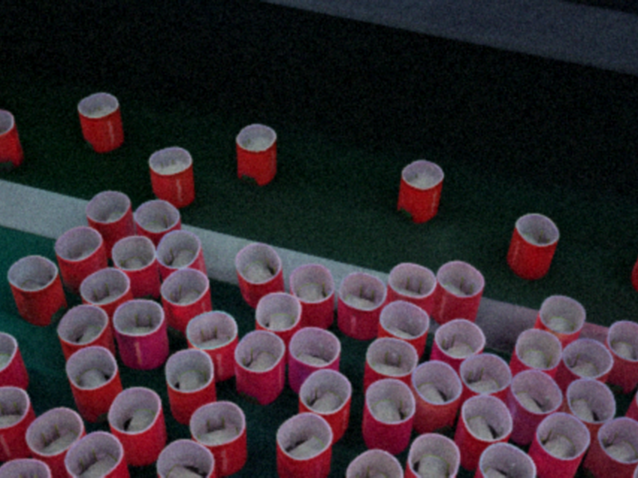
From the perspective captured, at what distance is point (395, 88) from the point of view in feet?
2.557

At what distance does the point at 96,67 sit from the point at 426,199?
12.72 inches

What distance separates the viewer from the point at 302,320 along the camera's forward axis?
1.898ft

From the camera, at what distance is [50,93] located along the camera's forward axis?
0.760 meters

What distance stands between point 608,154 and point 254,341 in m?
0.351

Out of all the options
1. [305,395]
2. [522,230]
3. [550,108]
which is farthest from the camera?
[550,108]

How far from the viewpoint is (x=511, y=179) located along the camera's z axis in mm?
705

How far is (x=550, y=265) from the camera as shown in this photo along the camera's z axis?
2.117 ft

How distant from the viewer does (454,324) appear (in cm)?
55.7

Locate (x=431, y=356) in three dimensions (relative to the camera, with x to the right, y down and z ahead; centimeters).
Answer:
(6.9, 7.2, 55.9)

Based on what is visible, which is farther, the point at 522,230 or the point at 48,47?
the point at 48,47

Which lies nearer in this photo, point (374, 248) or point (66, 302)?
point (66, 302)

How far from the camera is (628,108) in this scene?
30.36 inches

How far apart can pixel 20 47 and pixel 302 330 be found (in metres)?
0.424

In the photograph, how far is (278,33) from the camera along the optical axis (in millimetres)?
830

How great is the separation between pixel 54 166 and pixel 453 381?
0.355 metres

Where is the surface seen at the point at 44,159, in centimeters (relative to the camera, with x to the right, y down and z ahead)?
(-21.2, -6.2, 70.5)
